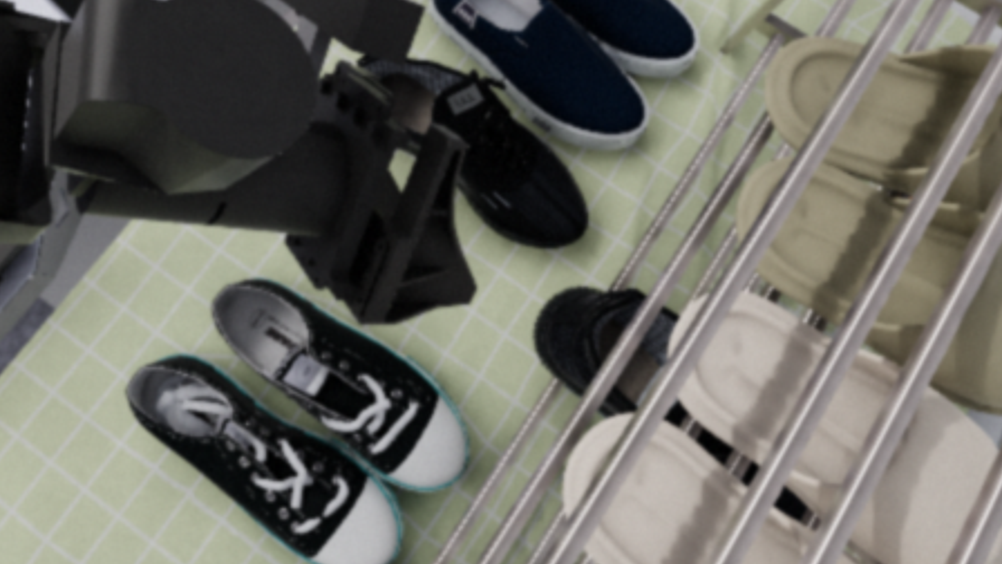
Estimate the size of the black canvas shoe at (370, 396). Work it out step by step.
Real size ~ 25.2 cm
Opposite edges: (236, 282), (462, 474)
Size in the image = sqrt((462 - 236)**2 + (474 - 282)**2) = 297 px
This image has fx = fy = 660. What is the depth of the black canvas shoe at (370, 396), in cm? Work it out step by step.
Distance from the camera = focal length * real size / size in the image = 660 * 25.2 / 297 = 56.0 cm
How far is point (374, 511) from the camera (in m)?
0.55
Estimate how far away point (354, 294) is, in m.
0.32
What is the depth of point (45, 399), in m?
0.60
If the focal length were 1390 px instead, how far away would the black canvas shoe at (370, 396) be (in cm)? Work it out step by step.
Distance from the camera = focal length * real size / size in the image = 1390 * 25.2 / 297 = 117.9 cm
